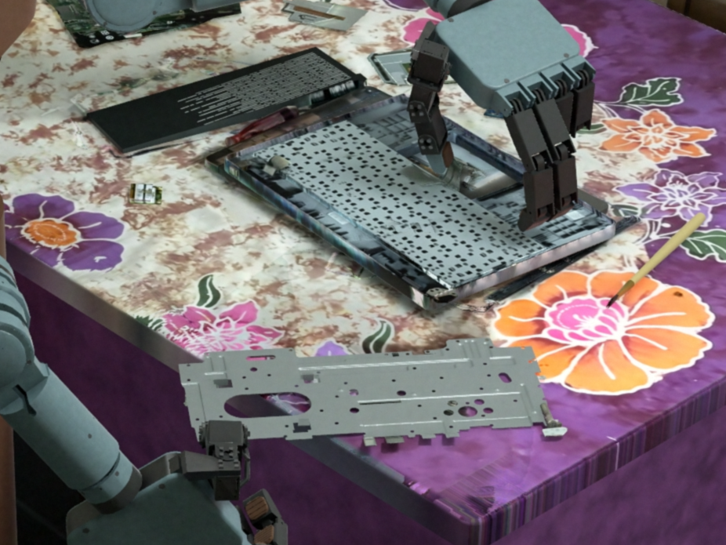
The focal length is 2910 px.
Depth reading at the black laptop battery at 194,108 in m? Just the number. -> 2.80
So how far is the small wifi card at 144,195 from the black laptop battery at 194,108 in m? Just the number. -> 0.17
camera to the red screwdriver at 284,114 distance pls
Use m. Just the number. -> 2.79
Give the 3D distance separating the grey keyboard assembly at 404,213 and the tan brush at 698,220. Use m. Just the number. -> 0.27
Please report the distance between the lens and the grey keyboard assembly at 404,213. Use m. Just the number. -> 2.62
